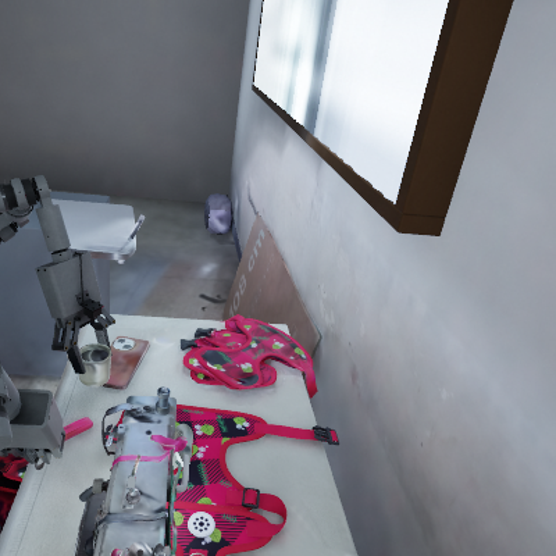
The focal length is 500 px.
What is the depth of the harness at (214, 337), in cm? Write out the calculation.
Real size ≈ 11.9 cm
Edge pixels: (194, 335), (245, 341)
Size in pixels = √((245 - 194)² + (341 - 335)²) = 51 px
Distance = focal length · real size / size in pixels = 500 · 11.9 / 51 = 116.7 cm
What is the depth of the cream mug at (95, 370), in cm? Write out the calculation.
Real size ≈ 8.1 cm
Edge pixels: (95, 343), (95, 386)
Size in pixels = 386 - 343 = 43 px
Distance = focal length · real size / size in pixels = 500 · 8.1 / 43 = 94.2 cm
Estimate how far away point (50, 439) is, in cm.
58.9
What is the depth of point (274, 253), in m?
2.14
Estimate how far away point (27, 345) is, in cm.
207.4
